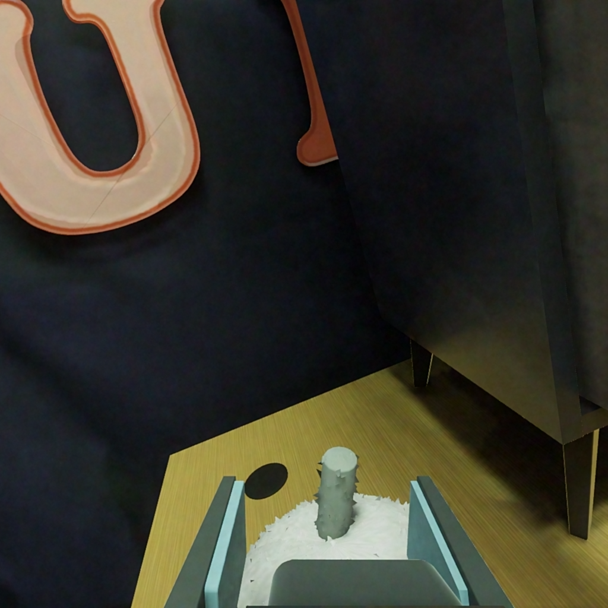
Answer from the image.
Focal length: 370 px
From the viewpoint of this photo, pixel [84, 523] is 0.627 m away.
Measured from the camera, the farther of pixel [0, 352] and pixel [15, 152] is pixel [0, 352].
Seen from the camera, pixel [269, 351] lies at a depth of 0.650 m.
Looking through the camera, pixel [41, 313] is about 0.566 m away.
